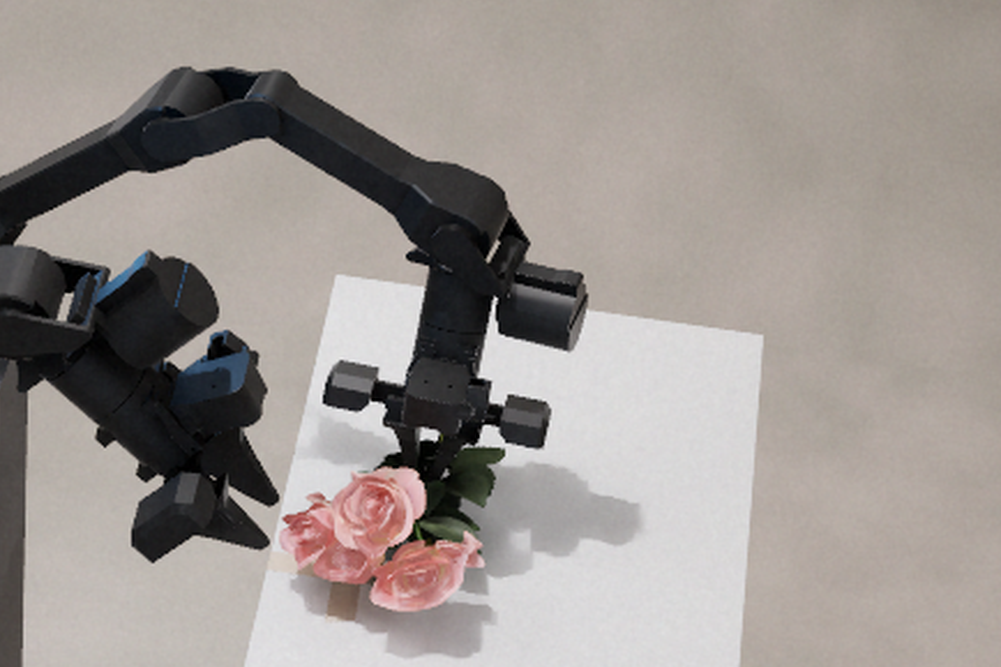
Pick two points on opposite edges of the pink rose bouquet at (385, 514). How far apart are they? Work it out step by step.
Real size ≈ 14.1 cm
Edges: (306, 500), (472, 531)
Apparent size = √((472 − 306)² + (531 − 500)²) = 169 px
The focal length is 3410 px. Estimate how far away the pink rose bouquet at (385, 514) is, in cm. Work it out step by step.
Distance = focal length × real size / apparent size = 3410 × 14.1 / 169 = 284.5 cm
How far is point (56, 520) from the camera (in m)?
3.983
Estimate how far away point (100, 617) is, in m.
3.860
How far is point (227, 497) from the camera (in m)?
2.404
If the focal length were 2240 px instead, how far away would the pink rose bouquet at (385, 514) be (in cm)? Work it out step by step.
Distance = focal length × real size / apparent size = 2240 × 14.1 / 169 = 186.9 cm
